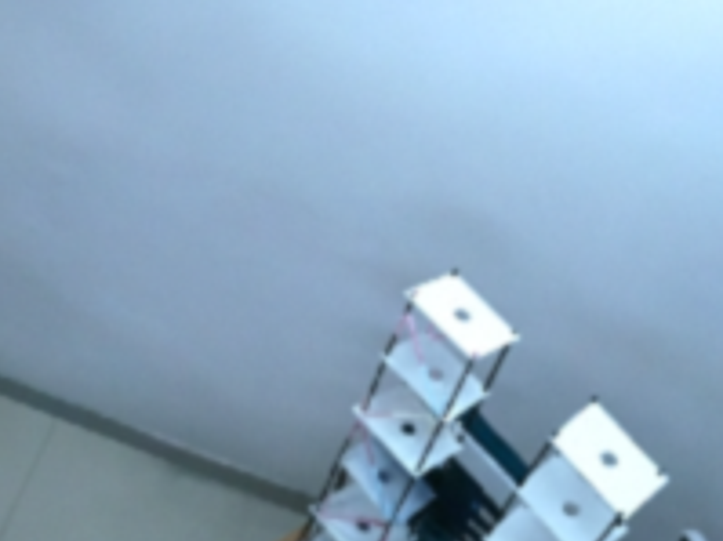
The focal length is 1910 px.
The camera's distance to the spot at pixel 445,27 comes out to 2.93 metres.
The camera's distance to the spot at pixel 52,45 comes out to 3.20 metres.
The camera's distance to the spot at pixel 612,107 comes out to 2.96 metres.
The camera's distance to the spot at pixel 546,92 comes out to 2.97 metres.
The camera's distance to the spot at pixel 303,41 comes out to 3.03 metres.
